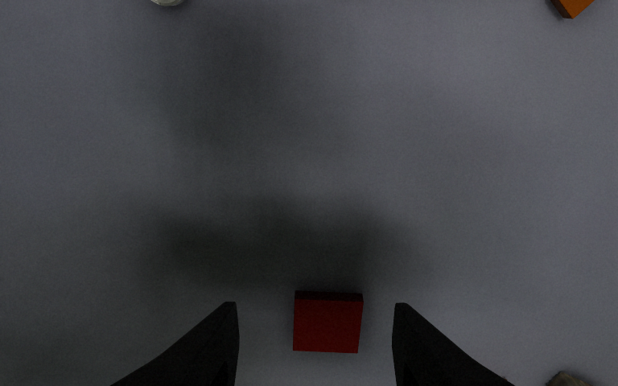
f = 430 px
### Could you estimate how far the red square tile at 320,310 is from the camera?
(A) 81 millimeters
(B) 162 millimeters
(B) 162 millimeters

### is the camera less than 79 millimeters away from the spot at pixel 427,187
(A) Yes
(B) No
(B) No

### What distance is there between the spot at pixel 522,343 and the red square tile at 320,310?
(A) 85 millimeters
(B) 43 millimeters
(A) 85 millimeters

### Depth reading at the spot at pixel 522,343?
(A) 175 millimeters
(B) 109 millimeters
(A) 175 millimeters

